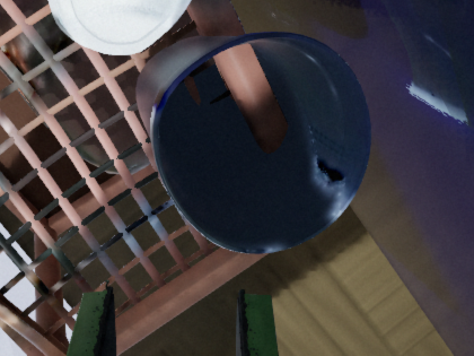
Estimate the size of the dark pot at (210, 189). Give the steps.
Real size ~ 9.1 cm
Opposite edges: (158, 169), (366, 101)
Size in the image = sqrt((366 - 158)**2 + (169 - 101)**2) = 219 px
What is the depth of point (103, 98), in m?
0.300
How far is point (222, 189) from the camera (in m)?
0.285
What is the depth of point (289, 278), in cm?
76.1
